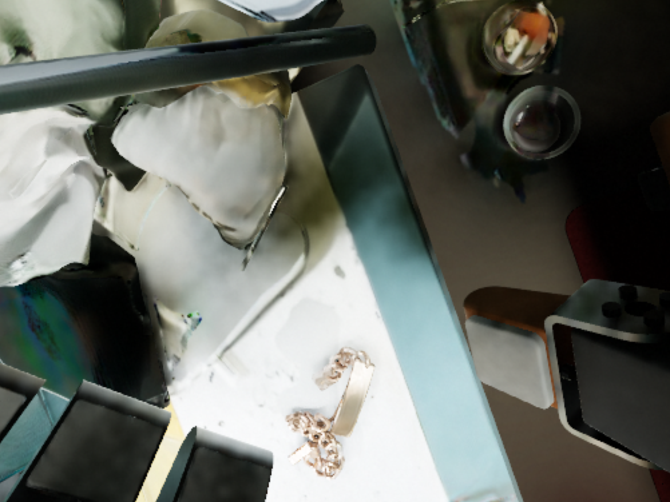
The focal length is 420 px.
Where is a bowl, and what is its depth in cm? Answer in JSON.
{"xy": [528, 131], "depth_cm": 57.2}
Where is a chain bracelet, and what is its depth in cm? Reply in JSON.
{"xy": [349, 403], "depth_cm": 21.6}
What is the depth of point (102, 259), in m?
0.230
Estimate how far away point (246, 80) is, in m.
0.175
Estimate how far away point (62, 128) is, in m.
0.198
